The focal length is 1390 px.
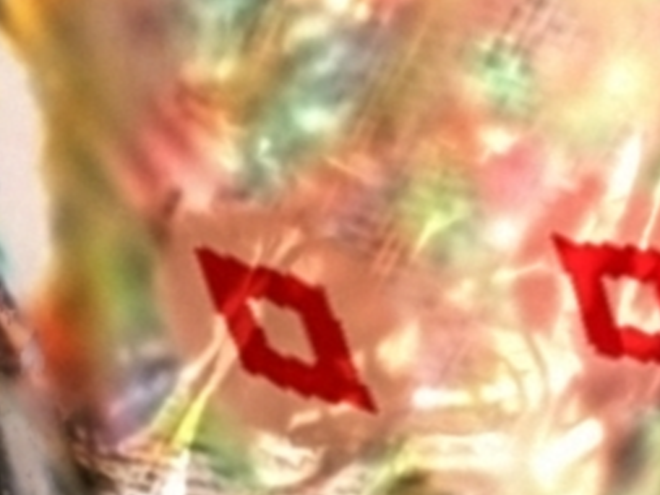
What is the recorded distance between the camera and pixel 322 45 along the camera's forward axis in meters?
0.106

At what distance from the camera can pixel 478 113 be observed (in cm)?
10.6

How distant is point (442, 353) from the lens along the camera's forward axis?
0.111 metres

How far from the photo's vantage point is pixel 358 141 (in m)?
0.106

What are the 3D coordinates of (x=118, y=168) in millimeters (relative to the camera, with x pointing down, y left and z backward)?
(-7, 18, -117)

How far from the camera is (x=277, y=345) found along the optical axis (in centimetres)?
11.3

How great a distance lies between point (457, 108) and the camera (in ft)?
0.347

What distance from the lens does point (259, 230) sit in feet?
0.361

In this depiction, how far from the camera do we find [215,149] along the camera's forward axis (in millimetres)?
110

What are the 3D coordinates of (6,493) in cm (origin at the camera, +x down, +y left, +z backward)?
(2.5, 3.3, -14.2)

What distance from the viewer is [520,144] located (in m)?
0.107

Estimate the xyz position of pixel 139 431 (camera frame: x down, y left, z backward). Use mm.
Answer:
(16, 16, -119)
